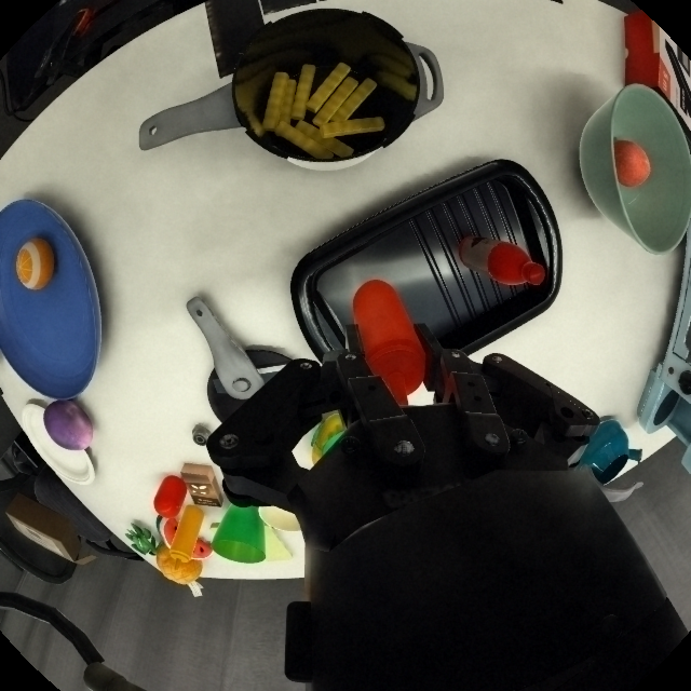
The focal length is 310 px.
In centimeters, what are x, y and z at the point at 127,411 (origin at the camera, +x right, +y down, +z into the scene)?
(-28.3, 8.6, 32.6)

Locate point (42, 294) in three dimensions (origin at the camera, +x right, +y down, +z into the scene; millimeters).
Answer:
(-368, -62, 242)

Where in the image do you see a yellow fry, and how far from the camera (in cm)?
(360, 123), 19.7 cm

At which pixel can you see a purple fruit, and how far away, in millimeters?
(72, 427), 285 millimeters

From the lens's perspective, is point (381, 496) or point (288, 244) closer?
point (381, 496)

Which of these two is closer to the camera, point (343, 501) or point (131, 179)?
point (343, 501)

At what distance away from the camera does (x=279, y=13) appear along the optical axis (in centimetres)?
15.4

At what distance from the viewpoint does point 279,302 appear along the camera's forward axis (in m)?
0.278

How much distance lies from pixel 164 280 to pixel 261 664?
961mm

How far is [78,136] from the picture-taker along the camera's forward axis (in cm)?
18.0

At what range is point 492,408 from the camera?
0.089 metres

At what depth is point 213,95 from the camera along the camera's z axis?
13.8cm

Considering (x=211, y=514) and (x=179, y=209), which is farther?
(x=211, y=514)

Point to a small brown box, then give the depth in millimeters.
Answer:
(206, 492), 367 millimeters

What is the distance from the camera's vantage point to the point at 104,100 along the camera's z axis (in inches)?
6.65

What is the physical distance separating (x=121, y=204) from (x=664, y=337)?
2.546ft

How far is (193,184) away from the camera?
0.735 ft

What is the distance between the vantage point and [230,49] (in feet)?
0.552

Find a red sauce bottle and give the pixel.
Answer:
(507, 258)

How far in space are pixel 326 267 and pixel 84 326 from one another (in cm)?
28.8

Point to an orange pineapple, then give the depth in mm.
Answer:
(189, 577), 428 mm
